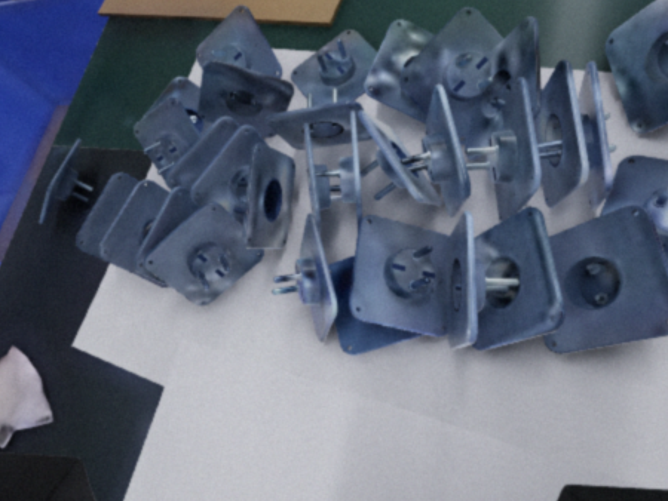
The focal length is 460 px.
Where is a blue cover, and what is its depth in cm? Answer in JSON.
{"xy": [413, 286], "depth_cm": 26.0}
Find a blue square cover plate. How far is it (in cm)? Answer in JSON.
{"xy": [322, 313], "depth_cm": 27.4}
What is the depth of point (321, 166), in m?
0.30
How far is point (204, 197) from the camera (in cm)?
31.3
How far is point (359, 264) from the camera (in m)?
0.27
